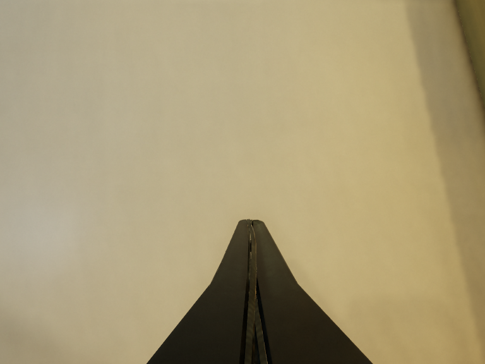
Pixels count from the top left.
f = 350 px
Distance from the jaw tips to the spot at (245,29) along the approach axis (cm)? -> 12.0
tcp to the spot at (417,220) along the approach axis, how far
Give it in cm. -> 4.6
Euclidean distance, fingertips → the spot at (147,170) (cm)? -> 7.1
